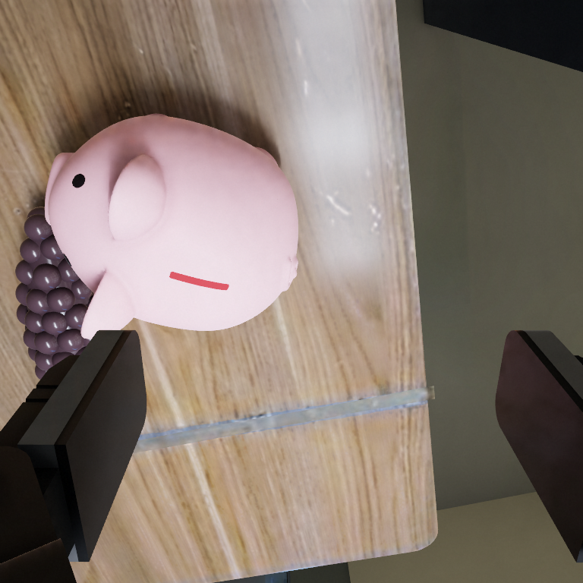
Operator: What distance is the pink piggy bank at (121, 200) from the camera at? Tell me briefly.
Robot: About 9.8 in.
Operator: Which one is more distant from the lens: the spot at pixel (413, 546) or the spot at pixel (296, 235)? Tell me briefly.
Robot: Farther: the spot at pixel (413, 546)
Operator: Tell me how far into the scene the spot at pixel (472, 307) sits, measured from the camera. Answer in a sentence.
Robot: It's roughly 58.5 in from the lens.
